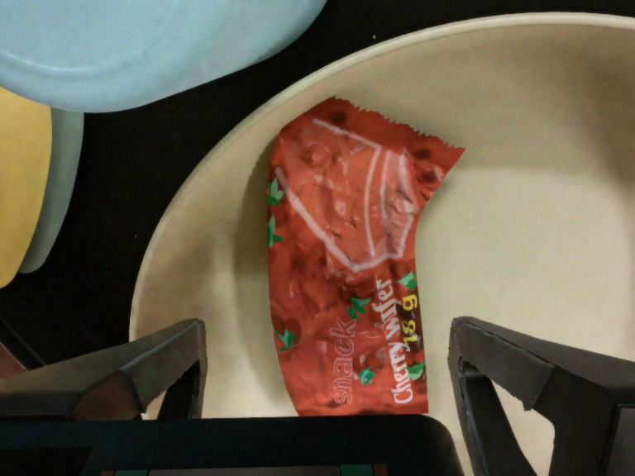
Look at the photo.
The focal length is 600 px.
Q1. Between the point at 137,2 and the red crumpled wrapper seen at 319,195, which is further from where the shot was taken?
A: the red crumpled wrapper seen at 319,195
B: the point at 137,2
A1. A

Q2. Which one is more in the foreground, the point at 247,183 or the point at 25,387?
A: the point at 247,183
B: the point at 25,387
A2. B

Q3. Could you estimate how far the point at 193,305 is from the camera?
A: 191 millimetres
B: 275 millimetres
C: 397 millimetres
A3. A

Q4. In this picture, how far from the camera is the point at 234,408?
A: 214 millimetres
B: 415 millimetres
C: 111 millimetres
D: 57 millimetres
A4. A

Q5. What is the true 3D distance from the point at 436,449 to the red crumpled wrapper seen at 319,195?
A: 222 millimetres
B: 102 millimetres
C: 47 millimetres
D: 486 millimetres
A5. B

